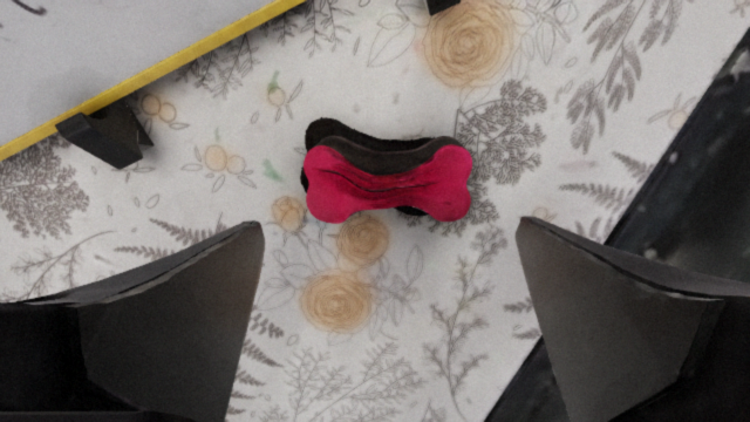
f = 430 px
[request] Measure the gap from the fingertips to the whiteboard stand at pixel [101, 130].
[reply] It measures 121 mm.
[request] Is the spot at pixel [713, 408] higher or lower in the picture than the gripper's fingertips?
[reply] The spot at pixel [713, 408] is lower in the picture.
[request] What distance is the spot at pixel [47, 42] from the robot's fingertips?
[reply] 131 mm.
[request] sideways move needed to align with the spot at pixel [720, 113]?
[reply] It's 154 mm right.
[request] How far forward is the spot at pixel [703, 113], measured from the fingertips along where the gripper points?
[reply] Still 70 mm.
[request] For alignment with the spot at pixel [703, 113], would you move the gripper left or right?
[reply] The answer is right.
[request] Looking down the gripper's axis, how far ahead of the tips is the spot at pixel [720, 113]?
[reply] The spot at pixel [720, 113]: 70 mm.
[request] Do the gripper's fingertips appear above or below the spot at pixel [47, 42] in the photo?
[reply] The gripper's fingertips appear below the spot at pixel [47, 42] in the photo.
